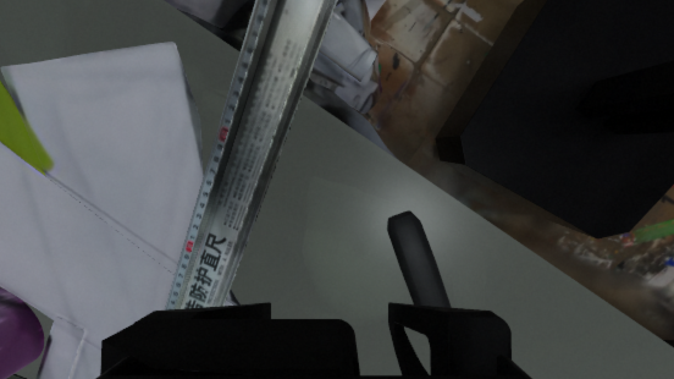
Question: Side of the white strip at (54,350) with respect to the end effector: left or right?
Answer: Left.

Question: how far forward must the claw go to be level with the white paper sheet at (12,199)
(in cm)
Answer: 5.0 cm.

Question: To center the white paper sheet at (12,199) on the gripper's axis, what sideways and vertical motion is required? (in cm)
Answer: 27.7 cm to the left, 7.4 cm up.

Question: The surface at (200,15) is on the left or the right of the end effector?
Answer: Left.

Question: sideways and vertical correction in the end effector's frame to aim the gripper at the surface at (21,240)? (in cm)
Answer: 28.3 cm to the left, 3.7 cm up.

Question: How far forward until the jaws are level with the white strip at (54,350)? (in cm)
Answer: 8.7 cm.

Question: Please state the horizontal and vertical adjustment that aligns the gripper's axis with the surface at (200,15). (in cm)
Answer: 18.9 cm to the left, 33.7 cm up.

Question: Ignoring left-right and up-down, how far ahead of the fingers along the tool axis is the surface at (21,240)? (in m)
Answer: 0.060 m.

